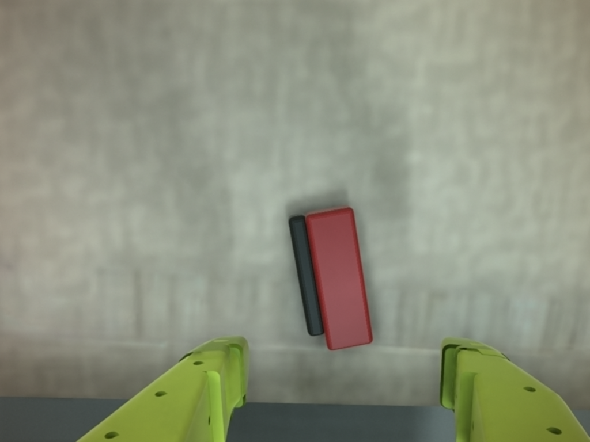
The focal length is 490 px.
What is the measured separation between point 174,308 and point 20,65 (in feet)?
0.214

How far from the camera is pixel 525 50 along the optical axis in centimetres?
11.4

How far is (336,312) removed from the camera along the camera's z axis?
0.116 m

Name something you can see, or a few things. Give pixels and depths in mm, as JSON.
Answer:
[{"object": "red block", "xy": [320, 236], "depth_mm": 112}]

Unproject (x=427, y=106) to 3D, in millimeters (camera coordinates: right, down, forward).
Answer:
(31, -27, 115)

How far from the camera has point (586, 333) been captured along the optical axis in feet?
0.420

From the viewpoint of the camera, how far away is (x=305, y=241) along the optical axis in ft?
0.372

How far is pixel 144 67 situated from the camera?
110 millimetres

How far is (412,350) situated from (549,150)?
60mm

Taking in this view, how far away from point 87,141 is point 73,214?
0.057ft

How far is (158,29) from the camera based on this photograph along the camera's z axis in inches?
4.29

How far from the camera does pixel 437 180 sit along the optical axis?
0.389ft

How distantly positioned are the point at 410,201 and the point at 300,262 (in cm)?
3.1

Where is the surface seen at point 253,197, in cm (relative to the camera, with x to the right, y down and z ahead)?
(-1.0, -0.6, 11.7)

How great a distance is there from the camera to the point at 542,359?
12.9cm
